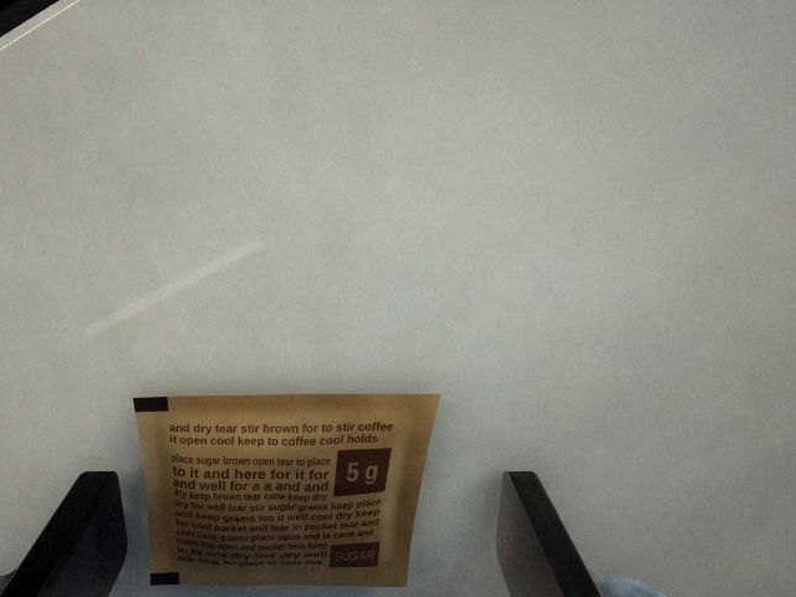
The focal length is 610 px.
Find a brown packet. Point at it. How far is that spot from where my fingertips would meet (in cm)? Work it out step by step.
Where the fingertips would meet: pixel (311, 477), depth: about 13.7 cm
Brown packet: pixel (281, 470), depth: about 13.4 cm
Forward = object depth - fingertip depth = 13.4 - 13.7 = -0.3 cm
Right of the fingertips: about -0.6 cm
Down from the fingertips: about -0.2 cm
Total distance = sqrt(forward^2 + right^2 + down^2) = sqrt((-0.3)^2 + (-0.6)^2 + (-0.2)^2) = 0.7 cm
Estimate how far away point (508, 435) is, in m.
0.14
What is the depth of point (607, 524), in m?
0.15
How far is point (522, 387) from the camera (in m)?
0.14
